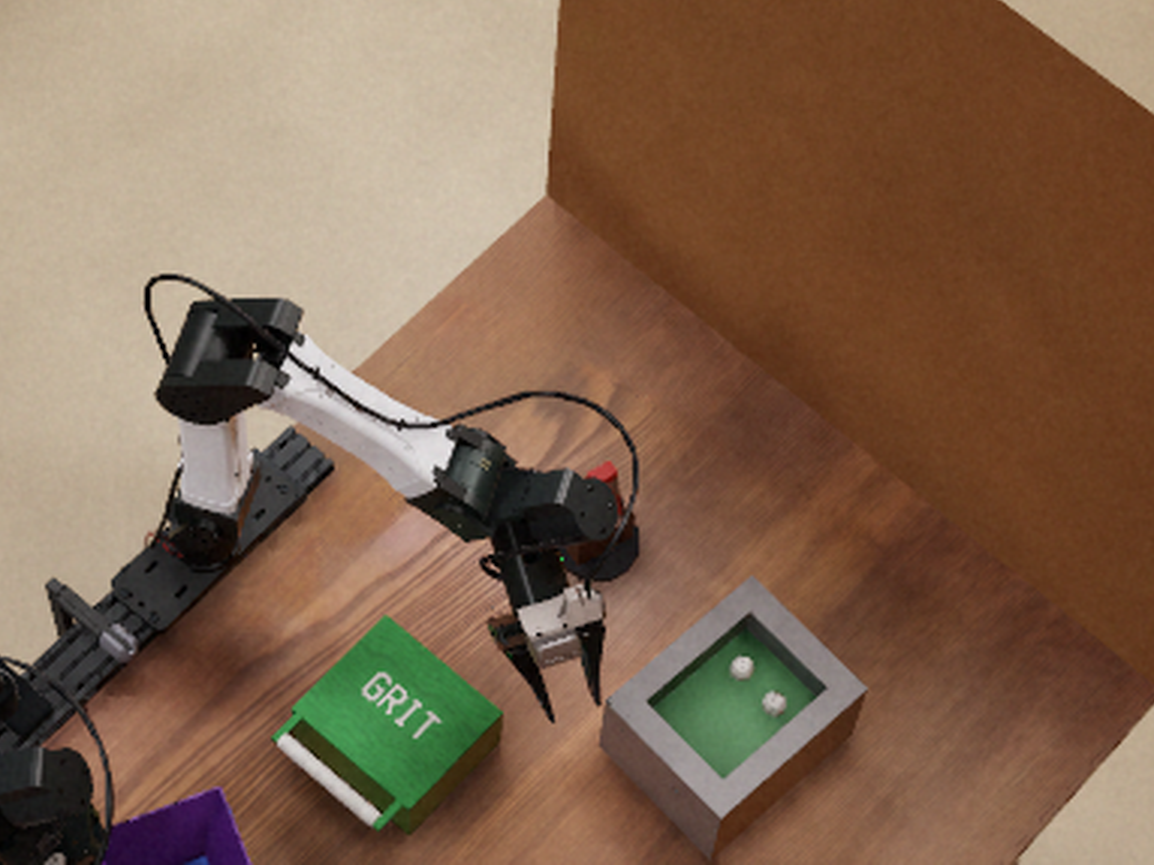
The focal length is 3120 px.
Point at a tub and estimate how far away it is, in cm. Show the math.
Position in the image: (658, 718)
Endpoints: (644, 792), (816, 639)
Apparent size = sqrt((816 - 644)^2 + (792 - 639)^2) = 230 px
Physical size: about 22.0 cm
Distance from the camera = focal length * physical size / apparent size = 3120 * 22.0 / 230 = 298.4 cm
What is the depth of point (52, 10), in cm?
422.8
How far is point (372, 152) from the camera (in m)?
4.156
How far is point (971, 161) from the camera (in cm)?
264.1
